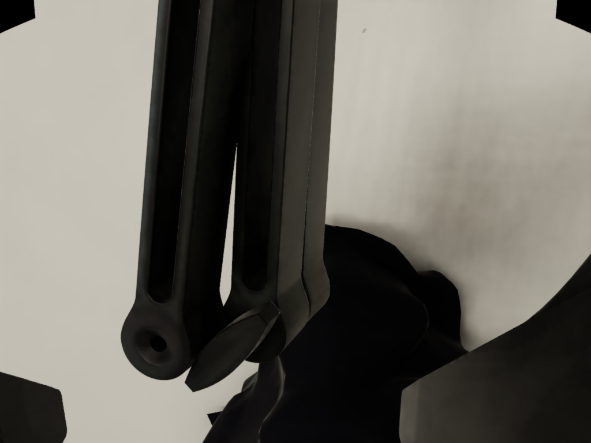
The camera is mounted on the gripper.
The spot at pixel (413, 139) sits 14.9 inches from the camera.
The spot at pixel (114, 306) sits 19.6 inches from the camera.
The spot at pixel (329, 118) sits 8.7 inches from the camera.
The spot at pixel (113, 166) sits 18.5 inches from the camera.
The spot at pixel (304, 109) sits 7.5 inches from the camera.
